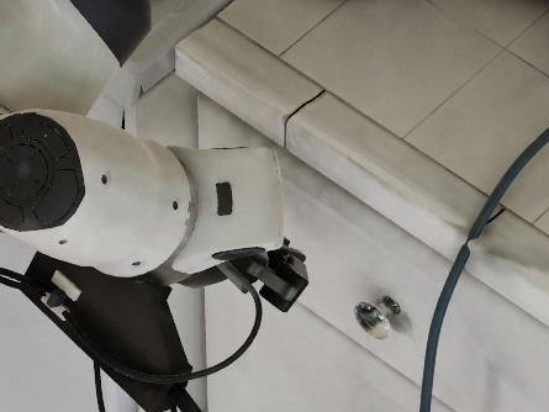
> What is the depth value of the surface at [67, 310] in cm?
178 centimeters
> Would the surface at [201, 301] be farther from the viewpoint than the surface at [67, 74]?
Yep
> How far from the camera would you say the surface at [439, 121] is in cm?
186 centimeters
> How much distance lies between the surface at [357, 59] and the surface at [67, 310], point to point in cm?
28 centimeters
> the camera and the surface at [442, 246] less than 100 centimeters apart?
Nope
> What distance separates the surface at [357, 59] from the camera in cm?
189 centimeters
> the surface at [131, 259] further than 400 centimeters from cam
Nope
